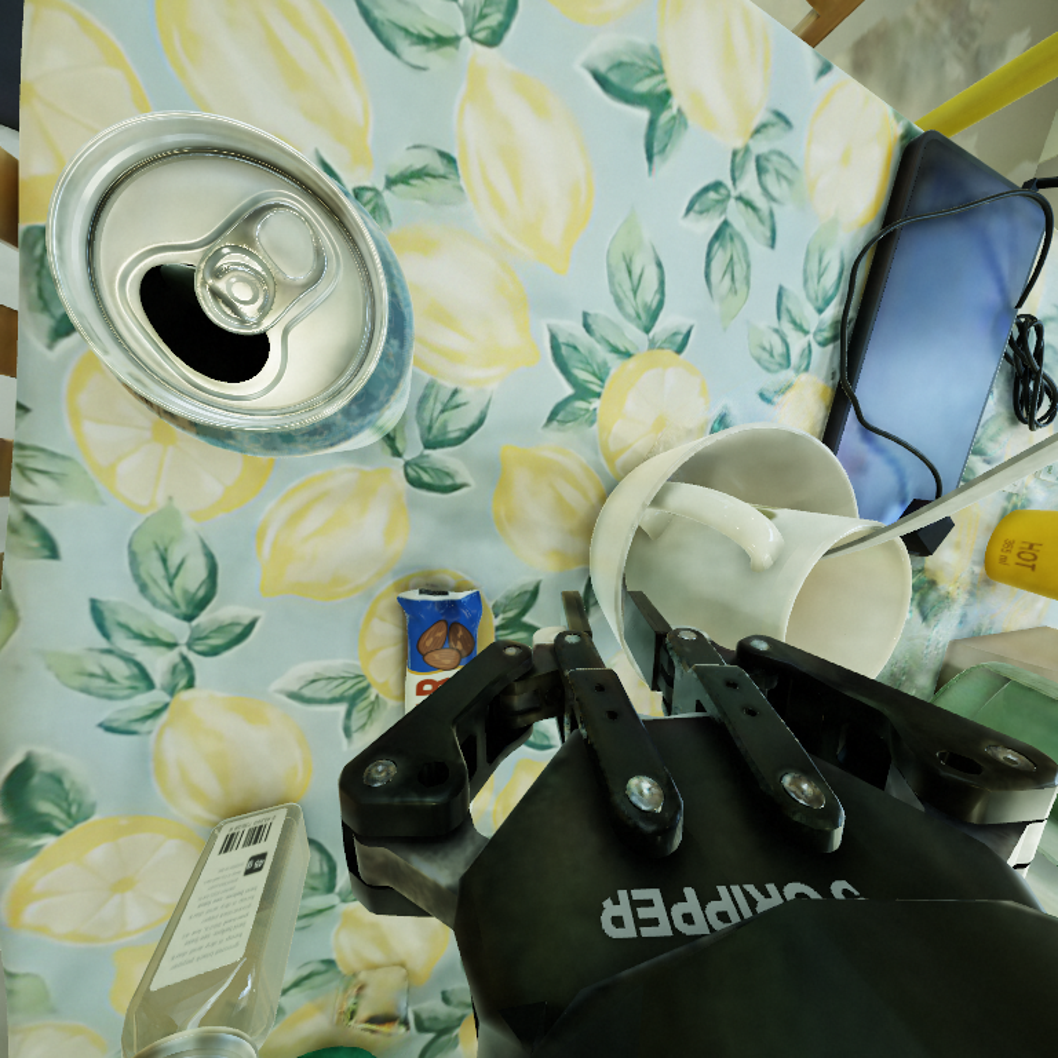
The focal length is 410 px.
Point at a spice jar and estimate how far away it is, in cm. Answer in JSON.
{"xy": [215, 912], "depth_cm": 17.1}
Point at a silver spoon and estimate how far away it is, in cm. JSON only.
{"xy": [937, 510], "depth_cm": 14.5}
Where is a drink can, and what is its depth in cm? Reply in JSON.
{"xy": [313, 325], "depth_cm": 8.4}
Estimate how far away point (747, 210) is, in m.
0.23
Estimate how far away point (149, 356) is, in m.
0.08
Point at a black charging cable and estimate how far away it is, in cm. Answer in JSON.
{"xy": [1031, 185], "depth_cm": 28.0}
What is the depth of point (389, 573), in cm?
21.6
